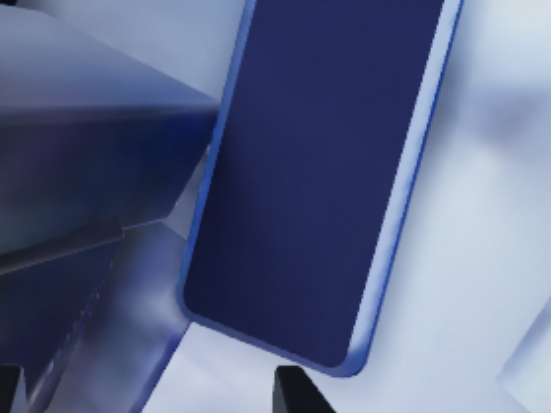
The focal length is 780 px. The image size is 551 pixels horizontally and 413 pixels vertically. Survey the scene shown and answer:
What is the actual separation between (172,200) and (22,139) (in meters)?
0.121

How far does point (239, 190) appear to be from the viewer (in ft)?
0.964

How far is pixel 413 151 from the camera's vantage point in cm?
27.4

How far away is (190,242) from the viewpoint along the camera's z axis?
0.993ft

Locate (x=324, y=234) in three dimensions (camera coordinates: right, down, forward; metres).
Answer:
(0.017, 0.009, 0.286)

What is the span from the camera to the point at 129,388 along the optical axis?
0.328 m

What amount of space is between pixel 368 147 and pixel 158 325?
0.113m

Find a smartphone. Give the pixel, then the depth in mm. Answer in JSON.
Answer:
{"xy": [340, 58], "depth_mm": 278}

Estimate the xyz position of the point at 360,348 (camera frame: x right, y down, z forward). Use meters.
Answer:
(0.028, 0.048, 0.287)

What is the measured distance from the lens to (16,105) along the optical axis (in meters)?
0.186

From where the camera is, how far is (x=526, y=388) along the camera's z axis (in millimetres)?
279

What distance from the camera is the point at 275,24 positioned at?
0.930 feet

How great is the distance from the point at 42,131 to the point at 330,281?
0.420 ft

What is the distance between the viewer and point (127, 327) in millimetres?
326

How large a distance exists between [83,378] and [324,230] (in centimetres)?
12.8
